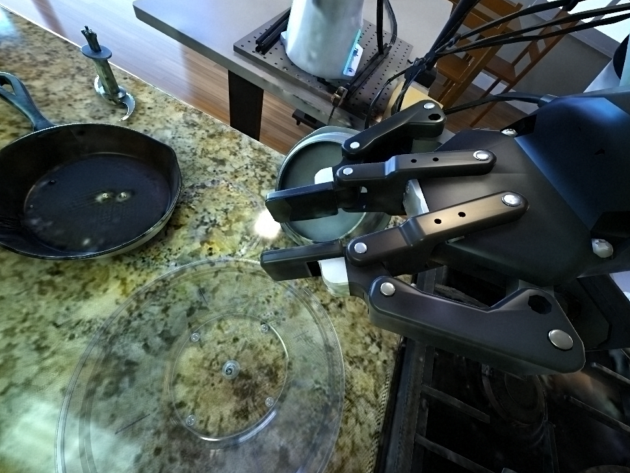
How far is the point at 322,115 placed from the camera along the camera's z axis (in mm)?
485

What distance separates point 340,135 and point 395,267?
0.172 m

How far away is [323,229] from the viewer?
256 mm

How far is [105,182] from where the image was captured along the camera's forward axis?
0.249 m

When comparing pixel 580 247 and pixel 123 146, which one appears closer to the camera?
pixel 580 247

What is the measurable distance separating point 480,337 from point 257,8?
32.60 inches

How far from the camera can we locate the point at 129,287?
0.215 meters

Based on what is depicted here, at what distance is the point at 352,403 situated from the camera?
0.224m

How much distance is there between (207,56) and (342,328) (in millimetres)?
586

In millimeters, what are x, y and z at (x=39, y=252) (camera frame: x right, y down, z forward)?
(-228, 14, 186)

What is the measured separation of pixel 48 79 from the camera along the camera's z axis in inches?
11.57

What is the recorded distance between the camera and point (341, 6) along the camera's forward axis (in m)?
0.416

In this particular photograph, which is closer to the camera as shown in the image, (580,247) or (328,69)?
(580,247)

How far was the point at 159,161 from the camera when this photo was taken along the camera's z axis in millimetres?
269

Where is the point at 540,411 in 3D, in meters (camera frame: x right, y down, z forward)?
(0.268, 0.208, 0.279)

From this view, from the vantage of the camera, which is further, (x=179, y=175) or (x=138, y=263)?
(x=179, y=175)

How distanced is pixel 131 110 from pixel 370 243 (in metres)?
0.370
